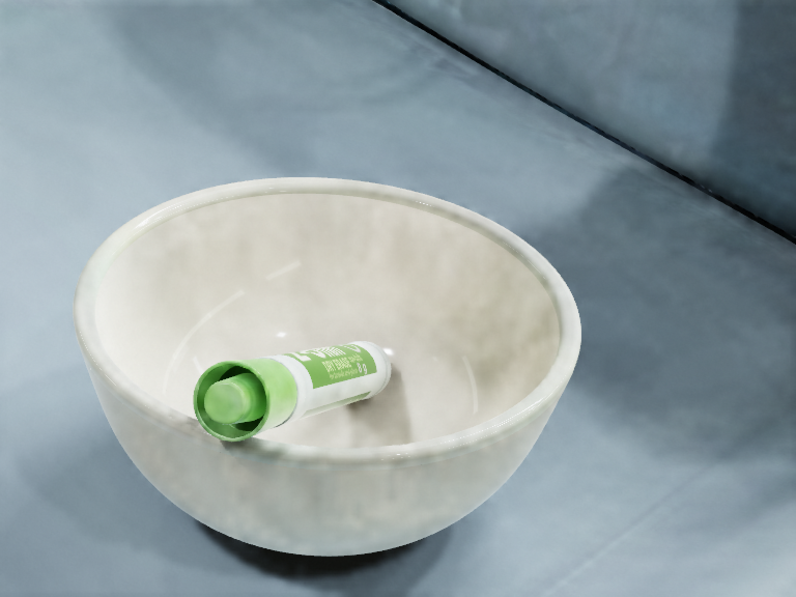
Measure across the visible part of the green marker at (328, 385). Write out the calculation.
Physical size ≈ 1.6 cm
Endpoints: (320, 348), (334, 408)
Apparent size = √((334 - 320)² + (408 - 348)²) = 62 px
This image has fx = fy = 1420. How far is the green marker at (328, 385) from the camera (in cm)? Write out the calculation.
Distance = focal length · physical size / apparent size = 1420 · 1.6 / 62 = 36.6 cm
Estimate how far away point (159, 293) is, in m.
0.402
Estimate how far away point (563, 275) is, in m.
0.496
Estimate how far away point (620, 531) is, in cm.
38.1
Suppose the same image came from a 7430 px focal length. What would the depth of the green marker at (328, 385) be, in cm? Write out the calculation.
Distance = focal length · physical size / apparent size = 7430 · 1.6 / 62 = 191.7 cm
